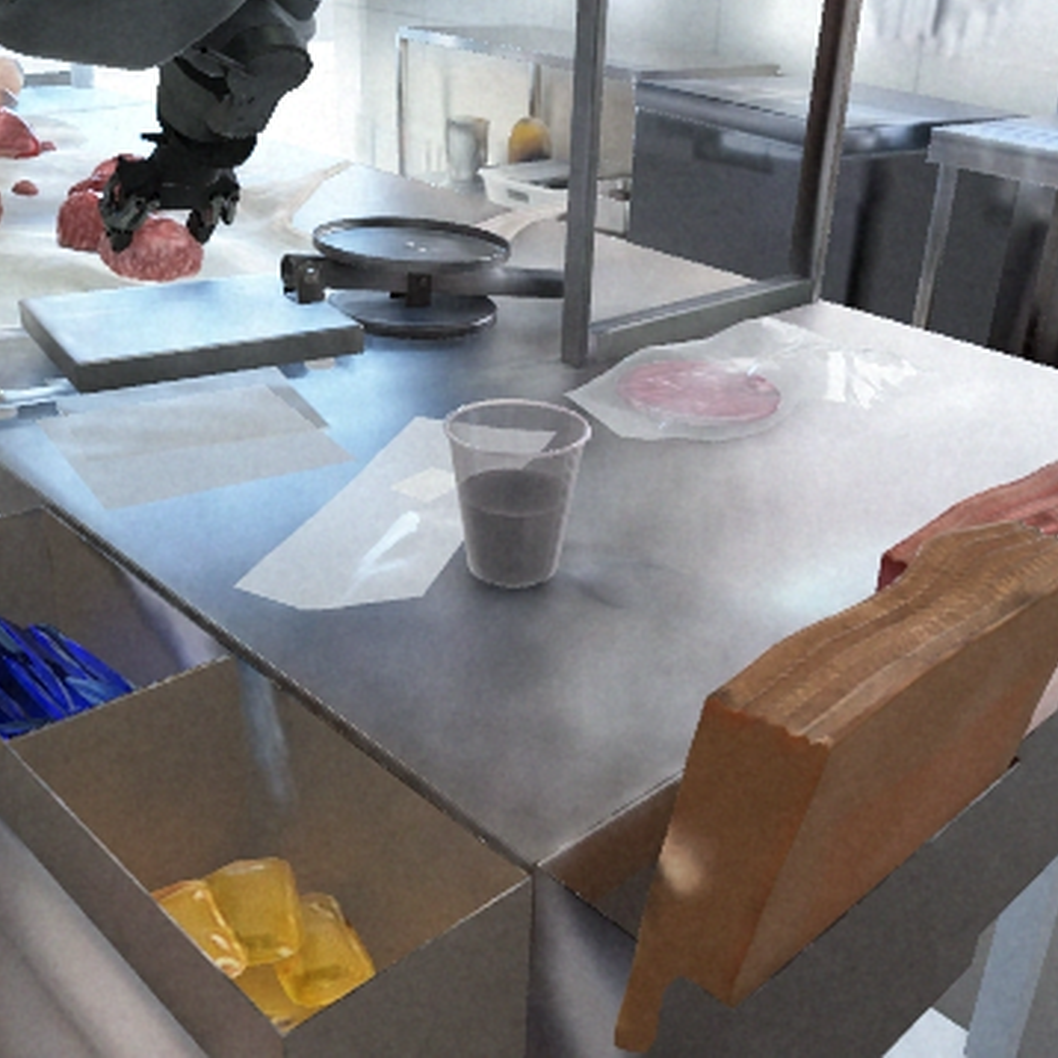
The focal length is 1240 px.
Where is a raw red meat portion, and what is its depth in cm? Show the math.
Pixel: (172, 246)
Edges: (97, 249), (203, 249)
Size in the image = 203 − 97 = 106 px
True size ≈ 8.5 cm
Depth = focal length × true size ÷ size in the image = 1240 × 8.5 ÷ 106 = 99.4 cm
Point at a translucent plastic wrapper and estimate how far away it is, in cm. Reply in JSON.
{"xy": [391, 545], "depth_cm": 67.1}
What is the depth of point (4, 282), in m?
1.042
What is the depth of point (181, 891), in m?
0.558
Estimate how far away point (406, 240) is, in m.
1.026
